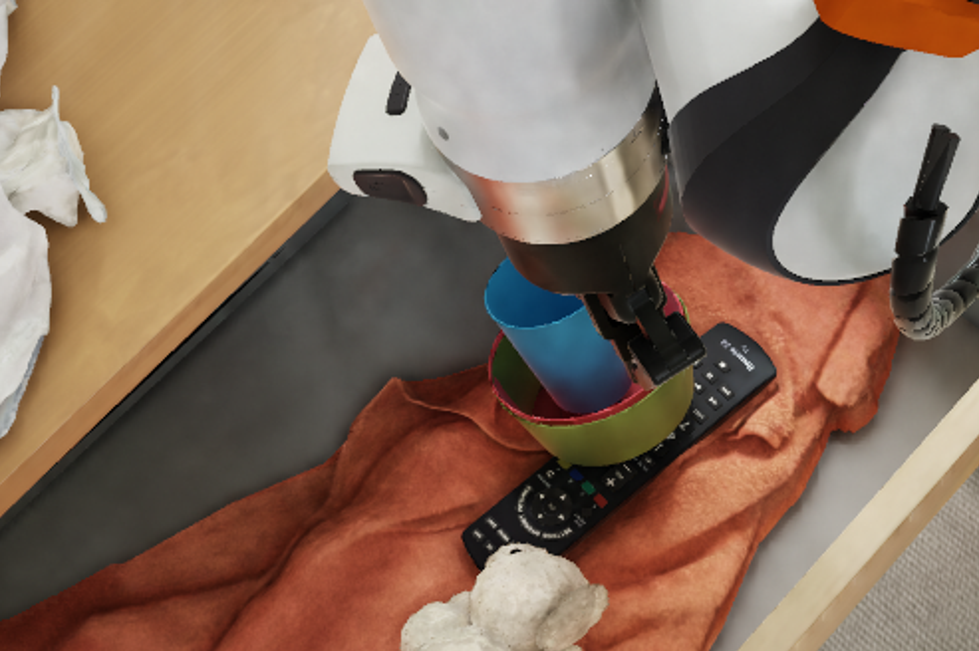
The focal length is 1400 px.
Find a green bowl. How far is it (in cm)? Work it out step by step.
Location: (616, 437)
Endpoints: (532, 434), (688, 408)
Size in the image = √((688 − 532)² + (434 − 408)²) = 158 px
Actual size ≈ 9.1 cm
Depth = focal length × actual size / size in the image = 1400 × 9.1 / 158 = 80.6 cm
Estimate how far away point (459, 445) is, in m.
0.830
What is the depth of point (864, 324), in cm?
84.4
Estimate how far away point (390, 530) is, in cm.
81.4
